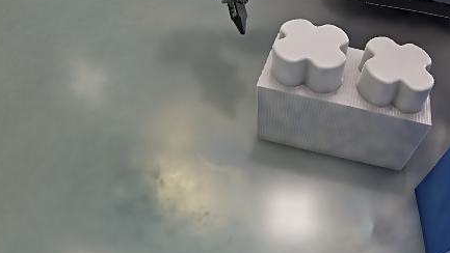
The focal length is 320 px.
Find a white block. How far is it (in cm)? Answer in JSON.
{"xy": [385, 92], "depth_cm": 47.7}
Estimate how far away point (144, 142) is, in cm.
63.0
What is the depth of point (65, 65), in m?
0.773
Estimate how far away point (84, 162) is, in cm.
59.4
